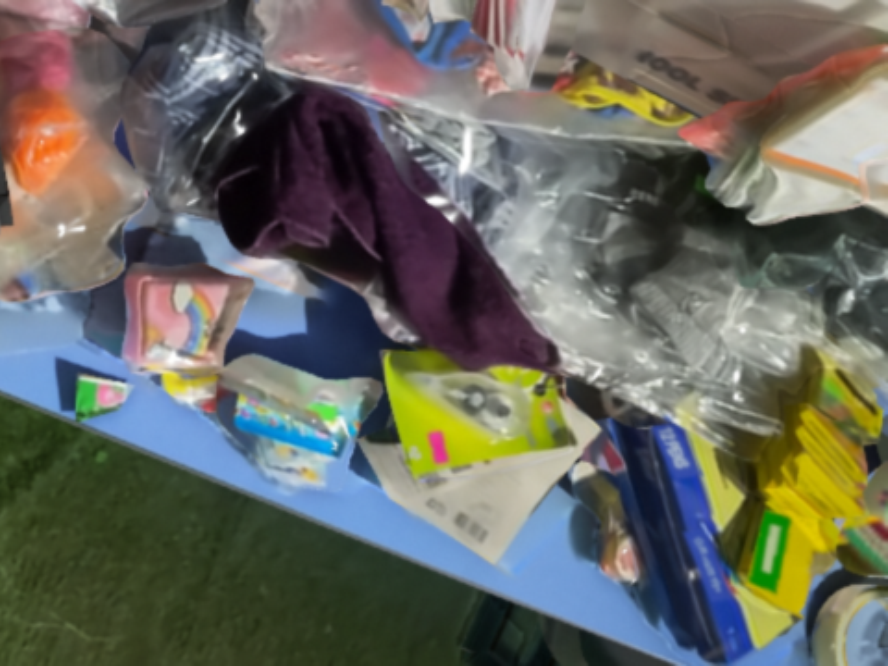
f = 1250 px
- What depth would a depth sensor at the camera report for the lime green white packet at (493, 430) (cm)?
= 91.3
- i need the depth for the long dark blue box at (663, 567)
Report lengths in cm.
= 97.1
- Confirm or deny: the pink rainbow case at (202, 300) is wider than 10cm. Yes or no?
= no
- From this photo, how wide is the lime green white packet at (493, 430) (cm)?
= 15.4
